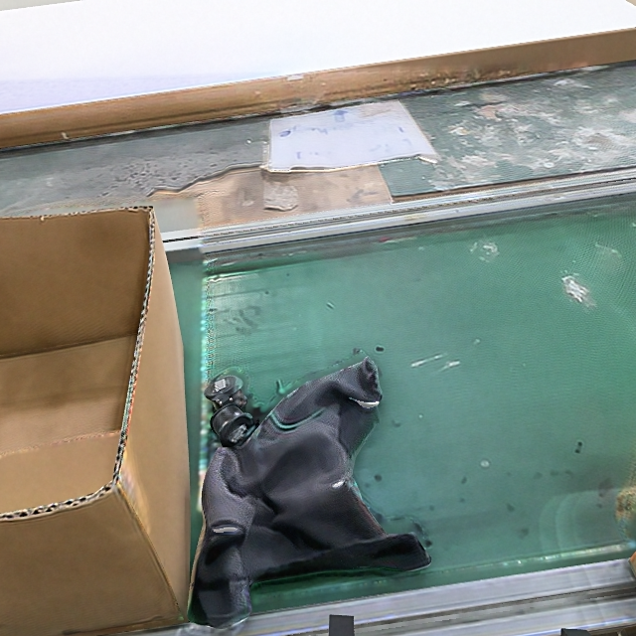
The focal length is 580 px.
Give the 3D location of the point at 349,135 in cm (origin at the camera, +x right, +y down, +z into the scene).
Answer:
(4.9, -28.6, 90.7)

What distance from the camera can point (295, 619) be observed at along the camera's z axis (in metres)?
0.391

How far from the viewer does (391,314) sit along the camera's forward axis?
627 mm

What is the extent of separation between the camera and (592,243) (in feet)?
2.245

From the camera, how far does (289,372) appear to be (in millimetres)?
580

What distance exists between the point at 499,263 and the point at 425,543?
1.151 feet

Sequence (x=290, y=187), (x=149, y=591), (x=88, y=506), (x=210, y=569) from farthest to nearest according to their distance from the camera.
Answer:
(x=290, y=187) > (x=210, y=569) > (x=149, y=591) > (x=88, y=506)

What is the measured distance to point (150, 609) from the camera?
385 millimetres

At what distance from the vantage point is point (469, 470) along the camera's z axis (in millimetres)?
487

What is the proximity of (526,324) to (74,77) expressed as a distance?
874 millimetres

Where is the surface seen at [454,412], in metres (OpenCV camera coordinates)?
(0.125, 0.087, 0.529)

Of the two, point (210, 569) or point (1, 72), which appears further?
point (1, 72)

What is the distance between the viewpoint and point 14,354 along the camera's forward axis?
58.5cm

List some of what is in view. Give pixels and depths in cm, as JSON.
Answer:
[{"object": "dark grey cloth", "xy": [269, 530], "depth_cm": 44.3}, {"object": "black component", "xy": [217, 393], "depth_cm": 53.2}]

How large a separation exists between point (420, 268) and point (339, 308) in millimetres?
114

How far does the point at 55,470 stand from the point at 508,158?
697mm

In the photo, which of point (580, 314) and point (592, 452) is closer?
point (592, 452)

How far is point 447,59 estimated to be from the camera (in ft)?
3.153
